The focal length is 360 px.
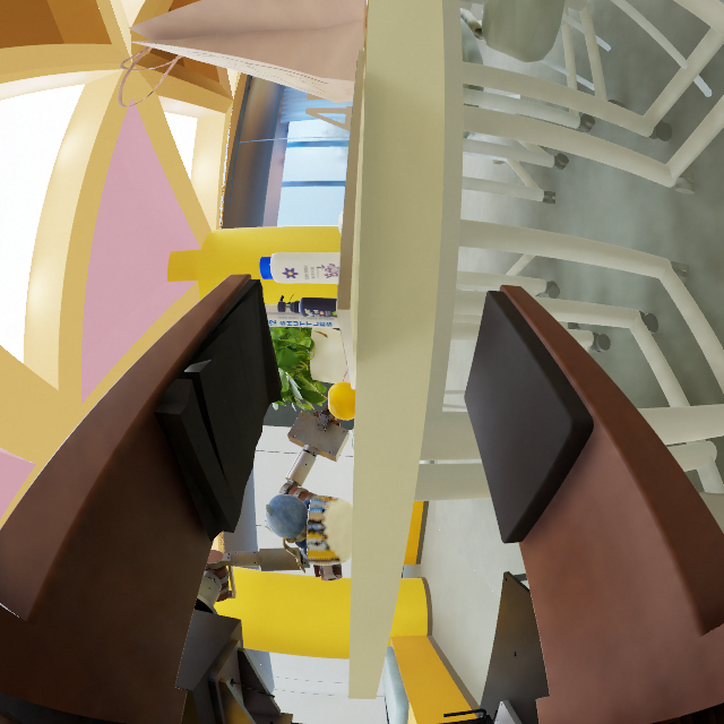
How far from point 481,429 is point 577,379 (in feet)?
0.089

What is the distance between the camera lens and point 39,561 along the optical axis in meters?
0.016

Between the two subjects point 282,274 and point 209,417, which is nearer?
point 209,417

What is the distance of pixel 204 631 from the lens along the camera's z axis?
54.4 centimetres

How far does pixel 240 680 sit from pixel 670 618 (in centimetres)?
87.5

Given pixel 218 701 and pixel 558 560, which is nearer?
pixel 558 560

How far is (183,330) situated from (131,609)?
0.113ft

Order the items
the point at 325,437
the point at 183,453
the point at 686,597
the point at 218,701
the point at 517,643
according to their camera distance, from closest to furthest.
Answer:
the point at 686,597
the point at 183,453
the point at 218,701
the point at 517,643
the point at 325,437

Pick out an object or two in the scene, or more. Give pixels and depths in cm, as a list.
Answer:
- white bottle (318, 268): 66.3 cm
- blue plush toy (287, 515): 45.4 cm
- pink gift bag (272, 32): 20.1 cm
- dark blue pump bottle (327, 309): 96.4 cm

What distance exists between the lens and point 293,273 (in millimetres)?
673

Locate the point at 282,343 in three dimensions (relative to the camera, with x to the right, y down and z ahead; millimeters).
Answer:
(-279, -65, 1233)

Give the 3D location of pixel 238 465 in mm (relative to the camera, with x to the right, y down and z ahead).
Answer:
(-19, 16, 51)

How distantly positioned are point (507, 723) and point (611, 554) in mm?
958

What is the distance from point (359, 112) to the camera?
0.259ft

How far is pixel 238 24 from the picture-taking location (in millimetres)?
194

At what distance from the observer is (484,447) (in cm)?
5.9

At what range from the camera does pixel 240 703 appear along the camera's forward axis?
0.416 metres

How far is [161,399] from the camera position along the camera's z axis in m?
0.034
